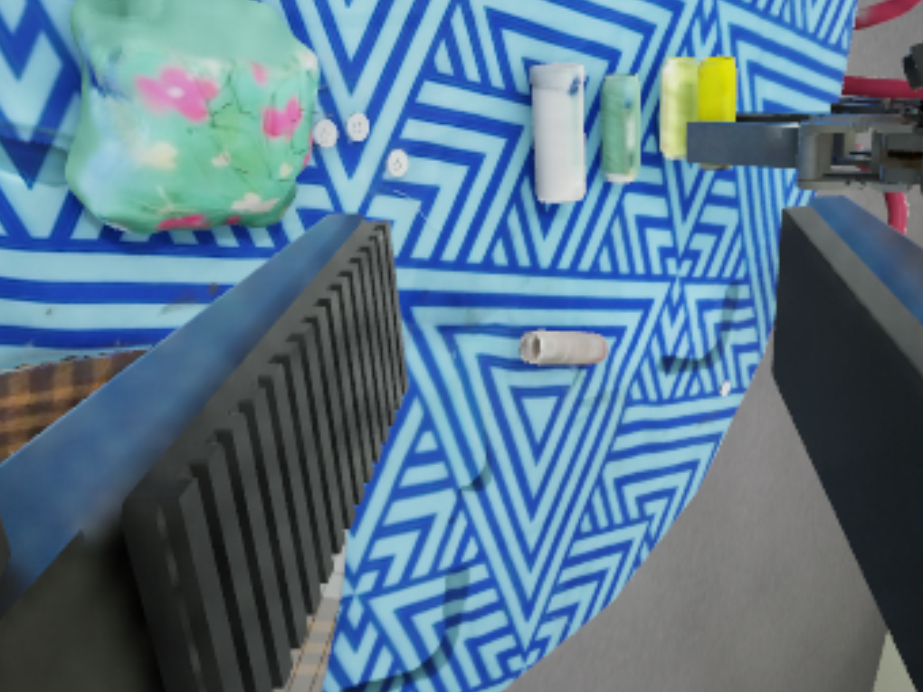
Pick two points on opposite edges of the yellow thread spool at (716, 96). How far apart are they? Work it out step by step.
True size ≈ 3.2 cm
Edges: (716, 56), (716, 121)
Size in pixels = 121 - 56 = 65 px
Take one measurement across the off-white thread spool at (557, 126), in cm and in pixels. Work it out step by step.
True size ≈ 6.8 cm
Edges: (556, 63), (559, 203)
Size in pixels = √((559 - 556)² + (203 - 63)²) = 140 px
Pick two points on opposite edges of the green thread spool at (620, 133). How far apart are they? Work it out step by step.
True size ≈ 5.7 cm
Edges: (620, 73), (620, 181)
Size in pixels = 181 - 73 = 108 px
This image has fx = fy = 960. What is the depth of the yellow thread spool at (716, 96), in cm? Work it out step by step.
Depth = focal length · true size / size in pixels = 960 · 3.2 / 65 = 47.3 cm
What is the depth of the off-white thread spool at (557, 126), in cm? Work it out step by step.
Depth = focal length · true size / size in pixels = 960 · 6.8 / 140 = 46.6 cm
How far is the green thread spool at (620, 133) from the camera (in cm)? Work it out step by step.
Depth = focal length · true size / size in pixels = 960 · 5.7 / 108 = 50.7 cm
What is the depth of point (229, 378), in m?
0.066
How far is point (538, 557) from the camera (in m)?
0.602
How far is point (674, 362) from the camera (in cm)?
66.1
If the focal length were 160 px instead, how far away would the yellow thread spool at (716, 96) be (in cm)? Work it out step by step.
Depth = focal length · true size / size in pixels = 160 · 3.2 / 65 = 7.9 cm
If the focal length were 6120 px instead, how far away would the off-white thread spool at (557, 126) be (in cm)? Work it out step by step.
Depth = focal length · true size / size in pixels = 6120 · 6.8 / 140 = 297.3 cm
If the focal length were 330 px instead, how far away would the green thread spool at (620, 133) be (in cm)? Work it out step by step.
Depth = focal length · true size / size in pixels = 330 · 5.7 / 108 = 17.4 cm
